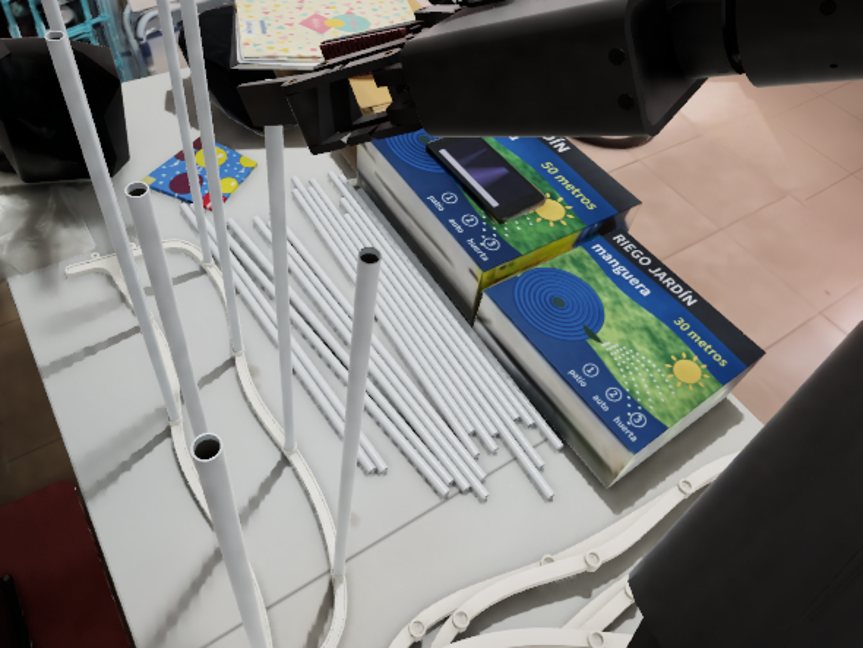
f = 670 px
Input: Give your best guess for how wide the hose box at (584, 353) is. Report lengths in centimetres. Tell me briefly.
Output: Something like 25.1 centimetres.
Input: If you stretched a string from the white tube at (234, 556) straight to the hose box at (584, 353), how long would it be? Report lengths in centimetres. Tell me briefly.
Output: Roughly 54.3 centimetres.
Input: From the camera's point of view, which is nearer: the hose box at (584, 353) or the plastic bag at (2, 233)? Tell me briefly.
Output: The hose box, I think.
